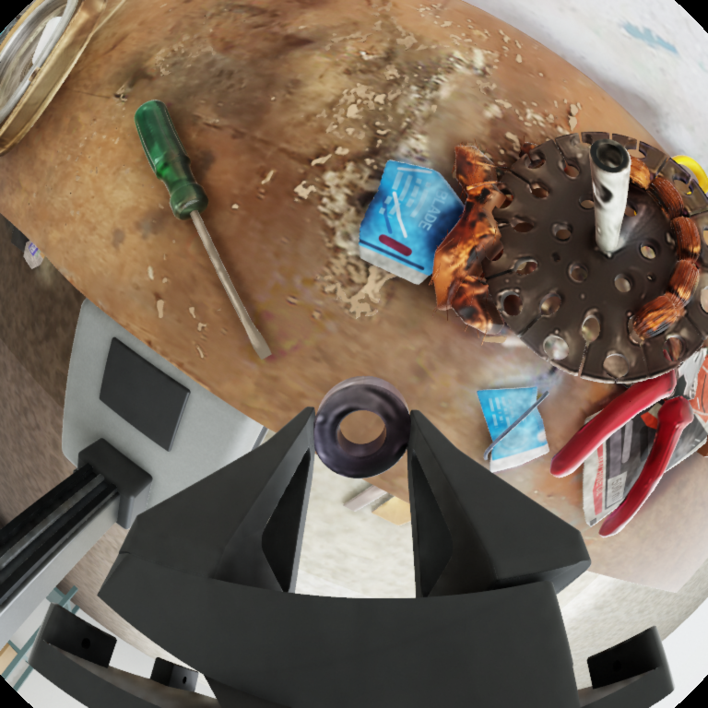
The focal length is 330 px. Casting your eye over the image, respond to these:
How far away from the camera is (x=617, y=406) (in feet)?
0.560

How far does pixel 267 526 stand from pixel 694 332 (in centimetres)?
19.3

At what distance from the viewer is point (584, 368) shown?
0.421ft

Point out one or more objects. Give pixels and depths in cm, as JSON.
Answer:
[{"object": "green handled screwdriver", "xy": [160, 132], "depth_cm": 14.8}, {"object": "red handled pliers", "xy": [584, 444], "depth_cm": 17.0}, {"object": "black perforated stator disk", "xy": [597, 252], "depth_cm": 12.6}, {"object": "dark thick ring", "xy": [325, 425], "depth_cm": 11.1}, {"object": "copper wire scraps", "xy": [473, 239], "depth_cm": 15.4}, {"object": "blue plastic packet", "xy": [526, 442], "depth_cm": 19.0}]

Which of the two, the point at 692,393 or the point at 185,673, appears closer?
the point at 185,673

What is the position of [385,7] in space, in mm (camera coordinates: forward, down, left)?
(138, -242, -22)

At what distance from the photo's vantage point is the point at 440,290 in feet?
0.552

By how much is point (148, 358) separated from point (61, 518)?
13.53 inches

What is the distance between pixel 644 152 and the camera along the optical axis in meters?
0.106

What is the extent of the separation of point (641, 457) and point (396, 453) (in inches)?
9.20

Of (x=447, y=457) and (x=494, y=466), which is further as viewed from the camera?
(x=494, y=466)

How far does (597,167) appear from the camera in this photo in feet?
0.236

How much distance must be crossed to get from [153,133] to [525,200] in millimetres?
227

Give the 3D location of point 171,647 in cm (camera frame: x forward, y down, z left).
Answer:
(2.8, 4.1, 2.5)

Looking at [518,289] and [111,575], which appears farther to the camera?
[518,289]

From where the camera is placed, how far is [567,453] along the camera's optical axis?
17.4 centimetres

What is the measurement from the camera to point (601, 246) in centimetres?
12.2

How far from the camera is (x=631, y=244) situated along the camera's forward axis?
0.114m
